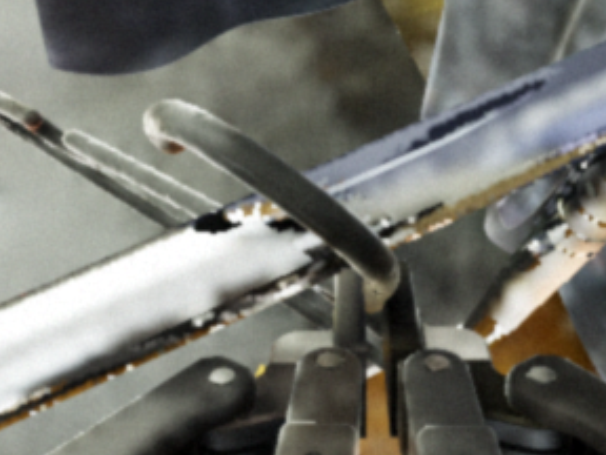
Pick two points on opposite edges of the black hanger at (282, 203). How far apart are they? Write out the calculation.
Physical span ≈ 5.4 cm
Opposite edges: (165, 101), (390, 296)
Span in the image = √((390 - 165)² + (296 - 101)²) = 298 px
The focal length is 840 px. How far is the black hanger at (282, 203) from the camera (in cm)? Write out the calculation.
Distance = focal length × physical span / span in the image = 840 × 5.4 / 298 = 15.2 cm
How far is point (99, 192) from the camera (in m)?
0.599
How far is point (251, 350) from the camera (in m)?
0.560
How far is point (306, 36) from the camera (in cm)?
64.6
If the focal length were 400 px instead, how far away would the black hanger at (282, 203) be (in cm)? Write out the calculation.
Distance = focal length × physical span / span in the image = 400 × 5.4 / 298 = 7.2 cm
